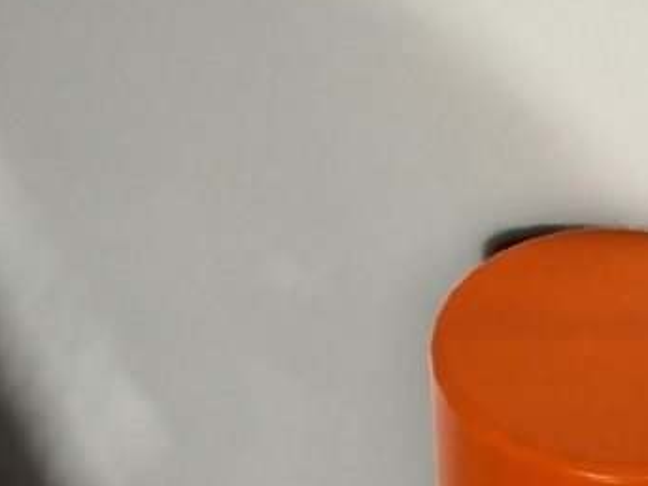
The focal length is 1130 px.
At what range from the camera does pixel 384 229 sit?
91 mm

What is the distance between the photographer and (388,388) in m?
0.102

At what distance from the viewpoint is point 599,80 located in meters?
0.078

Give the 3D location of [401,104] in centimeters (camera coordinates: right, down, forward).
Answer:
(0.6, -1.0, 8.4)

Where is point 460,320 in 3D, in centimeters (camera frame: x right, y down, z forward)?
(0.9, 0.5, 7.7)

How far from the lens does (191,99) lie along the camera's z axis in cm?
8.9

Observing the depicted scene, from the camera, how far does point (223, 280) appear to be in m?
0.099

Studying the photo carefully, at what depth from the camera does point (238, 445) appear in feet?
0.367

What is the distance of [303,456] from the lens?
0.110 m

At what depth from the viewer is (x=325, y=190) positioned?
91 mm

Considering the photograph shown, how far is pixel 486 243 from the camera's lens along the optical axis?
3.51 inches

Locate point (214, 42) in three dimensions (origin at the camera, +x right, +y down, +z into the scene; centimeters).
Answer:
(-0.8, -1.4, 8.6)
